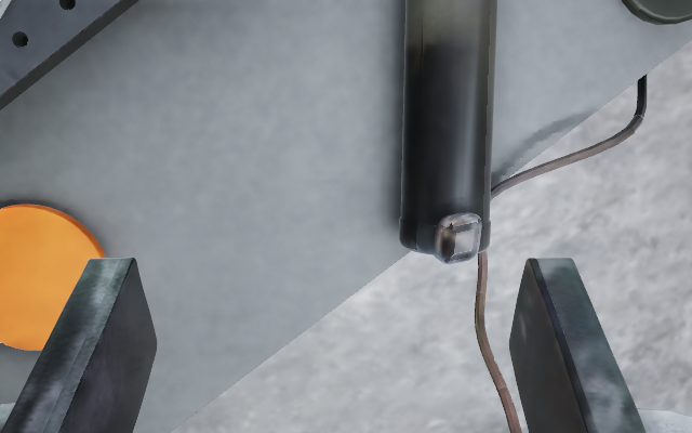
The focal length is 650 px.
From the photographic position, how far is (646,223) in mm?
1283

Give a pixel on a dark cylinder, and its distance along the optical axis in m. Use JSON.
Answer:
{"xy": [444, 205], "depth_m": 0.271}

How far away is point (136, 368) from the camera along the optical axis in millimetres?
99

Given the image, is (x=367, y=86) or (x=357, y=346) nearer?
(x=367, y=86)

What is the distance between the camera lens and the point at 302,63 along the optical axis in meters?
0.296

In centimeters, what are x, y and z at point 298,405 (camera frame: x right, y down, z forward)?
(-9.2, 37.1, 127.0)

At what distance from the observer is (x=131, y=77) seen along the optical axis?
0.291 metres

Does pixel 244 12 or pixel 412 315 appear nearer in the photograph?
pixel 244 12

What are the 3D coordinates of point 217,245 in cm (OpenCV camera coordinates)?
(-6.1, 1.4, 30.7)

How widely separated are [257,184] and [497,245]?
1018 millimetres

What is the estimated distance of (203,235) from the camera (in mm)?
305

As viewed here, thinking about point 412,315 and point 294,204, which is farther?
point 412,315

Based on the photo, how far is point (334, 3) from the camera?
293 mm

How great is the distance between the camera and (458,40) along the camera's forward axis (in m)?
0.261

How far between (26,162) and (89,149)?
29 millimetres

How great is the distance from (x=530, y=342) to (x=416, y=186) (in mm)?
182

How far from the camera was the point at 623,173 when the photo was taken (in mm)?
1264

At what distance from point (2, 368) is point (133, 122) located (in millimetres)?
133
